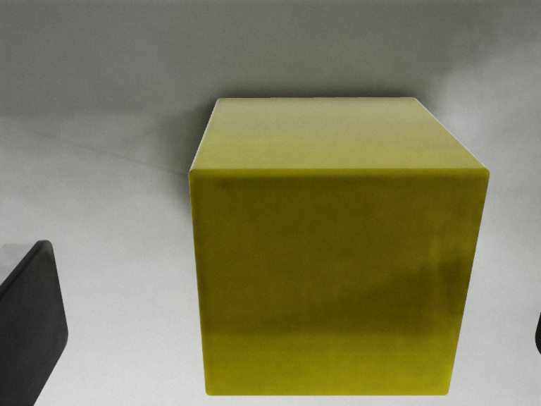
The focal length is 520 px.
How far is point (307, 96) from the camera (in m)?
0.13
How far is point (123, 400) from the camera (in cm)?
17.1
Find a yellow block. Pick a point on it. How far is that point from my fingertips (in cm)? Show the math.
Where the fingertips would meet: pixel (299, 255), depth ~ 10.2 cm
Yellow block: pixel (311, 198), depth ~ 8.5 cm
Forward = object depth - fingertip depth = 8.5 - 10.2 = -1.7 cm
Right of the fingertips ~ 0.1 cm
Down from the fingertips ~ -1.1 cm
Total distance = sqrt(forward**2 + right**2 + down**2) = sqrt((-1.7)**2 + 0.1**2 + (-1.1)**2) = 2.0 cm
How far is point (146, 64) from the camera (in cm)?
12.5
